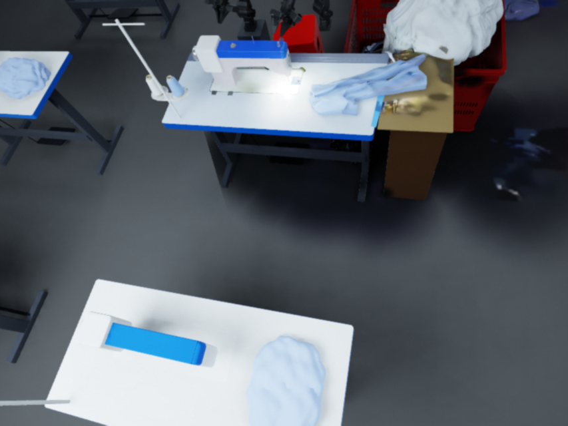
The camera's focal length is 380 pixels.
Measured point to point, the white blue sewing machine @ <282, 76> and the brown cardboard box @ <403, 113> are 2.2 feet apart.
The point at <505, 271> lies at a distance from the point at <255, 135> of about 6.1 feet.
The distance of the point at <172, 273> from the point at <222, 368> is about 3.8 feet.
